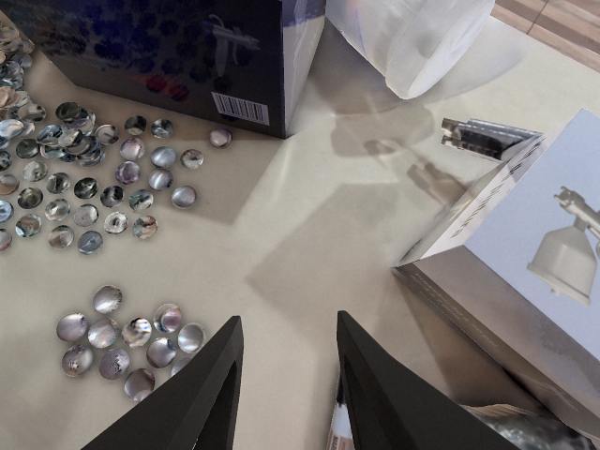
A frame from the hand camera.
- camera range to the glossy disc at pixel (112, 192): 25.0 centimetres
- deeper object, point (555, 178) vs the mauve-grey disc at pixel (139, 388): The mauve-grey disc at pixel (139, 388)
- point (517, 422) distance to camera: 17.2 centimetres
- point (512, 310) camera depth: 15.5 centimetres
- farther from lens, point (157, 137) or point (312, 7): Point (157, 137)
